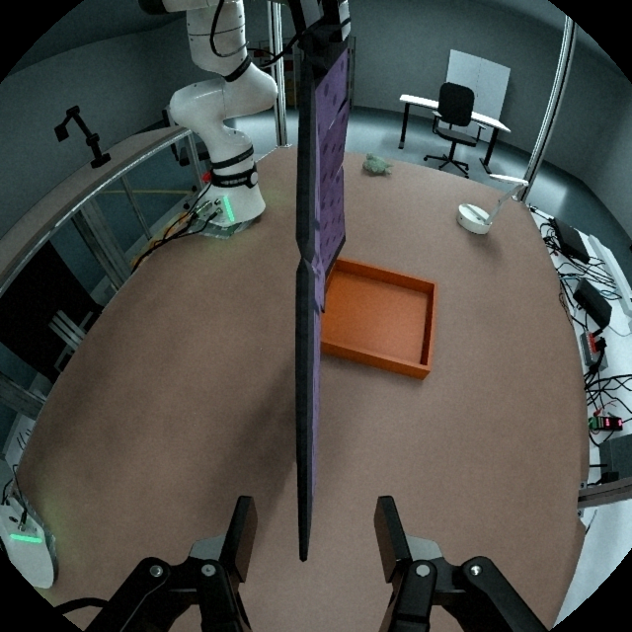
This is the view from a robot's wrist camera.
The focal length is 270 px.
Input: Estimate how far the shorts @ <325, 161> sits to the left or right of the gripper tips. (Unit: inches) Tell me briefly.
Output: About 0.3 inches right.
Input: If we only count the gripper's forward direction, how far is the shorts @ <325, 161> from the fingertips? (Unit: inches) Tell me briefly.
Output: 4.0 inches ahead.
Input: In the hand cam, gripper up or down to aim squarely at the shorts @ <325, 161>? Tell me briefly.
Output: Up, as the camera sees it.
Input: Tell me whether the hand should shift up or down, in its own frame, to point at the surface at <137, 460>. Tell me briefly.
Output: It's down in the gripper's frame.
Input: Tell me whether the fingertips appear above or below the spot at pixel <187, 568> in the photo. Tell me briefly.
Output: In the photo, the fingertips are above the spot at pixel <187, 568>.
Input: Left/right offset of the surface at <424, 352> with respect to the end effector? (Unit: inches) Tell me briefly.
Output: Something like 7.9 inches right.
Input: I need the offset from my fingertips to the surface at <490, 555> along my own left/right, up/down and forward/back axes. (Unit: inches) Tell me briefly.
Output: I'd say 11.2 inches right, 12.6 inches down and 3.4 inches forward.
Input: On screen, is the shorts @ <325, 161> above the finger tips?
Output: Yes.
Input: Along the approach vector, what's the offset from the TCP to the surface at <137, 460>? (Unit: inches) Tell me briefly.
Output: It's 8.4 inches.
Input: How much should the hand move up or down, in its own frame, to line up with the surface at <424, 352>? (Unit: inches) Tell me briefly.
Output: Move the gripper 1.7 inches down.
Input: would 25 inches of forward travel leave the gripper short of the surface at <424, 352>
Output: no
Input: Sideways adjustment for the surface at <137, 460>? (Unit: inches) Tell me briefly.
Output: Estimate: 12.3 inches left.
